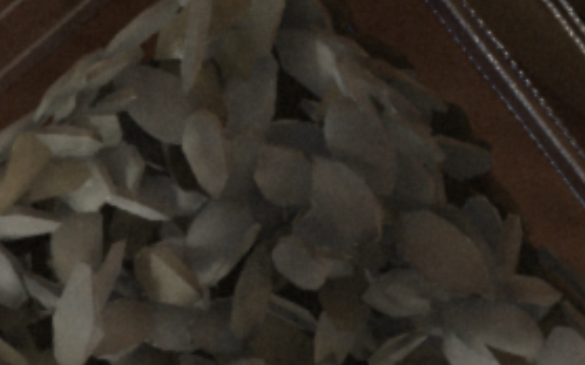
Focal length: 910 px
Less than 20 cm between the lens and the point at [256, 124]?
(a) Yes
(b) No
a
Not the pixel distance, the real one: how far is the point at [204, 357] from the point at [242, 72]?
(a) 3 cm
(b) 6 cm
b
What's the camera's distance to the point at [166, 114]?
(a) 15 cm
(b) 22 cm
a
Please report the distance between the lens and the point at [204, 357].
(a) 33 cm
(b) 18 cm
(c) 10 cm
(d) 6 cm
b
Depth of the point at [242, 72] from the viewer?
(a) 10 cm
(b) 16 cm
(c) 26 cm
b
Need depth of the point at [359, 51] from the camera.
(a) 8 cm
(b) 4 cm
(c) 31 cm
(d) 16 cm
d
How far away does the point at [388, 212] sit from the point where this was shot?
(a) 16 cm
(b) 125 cm
(c) 63 cm
(d) 31 cm
a
How far is the point at [254, 317] from where the picture was taken?
(a) 11 cm
(b) 24 cm
(c) 17 cm
(d) 8 cm
c
